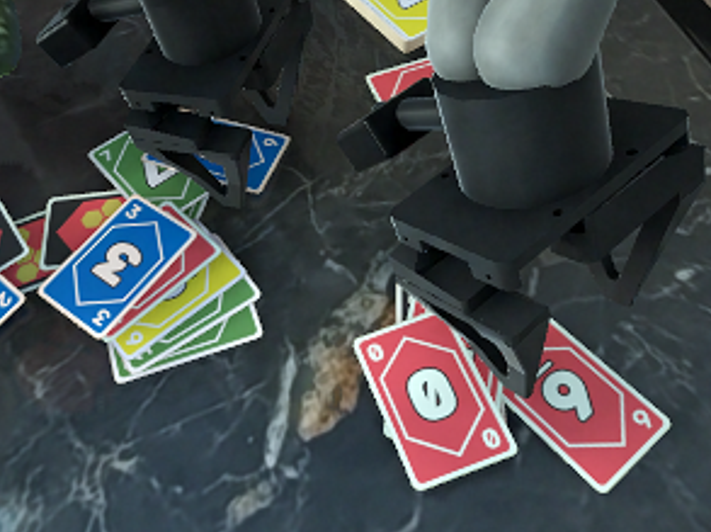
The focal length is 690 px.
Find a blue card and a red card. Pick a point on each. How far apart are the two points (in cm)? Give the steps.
Blue card: pixel (137, 261), depth ≈ 41.6 cm
Red card: pixel (445, 389), depth ≈ 36.3 cm
Offset in the image plane ≈ 18.6 cm
Depth offset = 41.6 - 36.3 = 5.3 cm
Straight-line distance = √(offset in the image plane² + depth offset²) = √(18.6² + 5.3²) = 19.3 cm
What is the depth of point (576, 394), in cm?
36.1
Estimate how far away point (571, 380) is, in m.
0.365
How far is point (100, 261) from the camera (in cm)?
41.8
